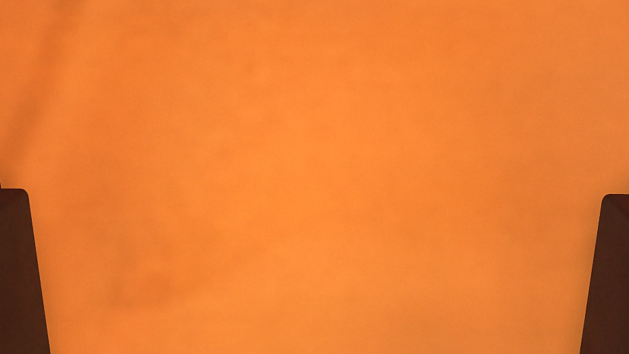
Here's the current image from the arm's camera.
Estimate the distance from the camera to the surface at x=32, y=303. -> 63 mm
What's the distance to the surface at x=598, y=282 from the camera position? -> 62 mm
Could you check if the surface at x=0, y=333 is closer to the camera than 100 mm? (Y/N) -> Y
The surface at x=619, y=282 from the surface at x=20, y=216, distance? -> 51 mm
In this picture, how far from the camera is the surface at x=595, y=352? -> 62 mm
